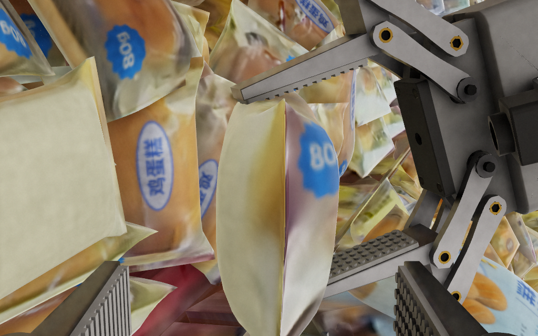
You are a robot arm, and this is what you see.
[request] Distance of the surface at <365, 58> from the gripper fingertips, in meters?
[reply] 0.106 meters.
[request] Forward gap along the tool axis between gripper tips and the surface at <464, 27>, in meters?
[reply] 0.077 meters.
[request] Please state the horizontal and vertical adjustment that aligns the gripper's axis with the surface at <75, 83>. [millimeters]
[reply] Left: 91 millimeters, up: 58 millimeters.
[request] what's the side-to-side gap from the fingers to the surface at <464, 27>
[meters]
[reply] Right: 0.084 meters.
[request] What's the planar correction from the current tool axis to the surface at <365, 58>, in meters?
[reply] Right: 0.042 meters, up: 0.071 meters.
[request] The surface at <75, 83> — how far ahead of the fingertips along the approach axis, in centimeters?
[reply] 11.0 centimeters.
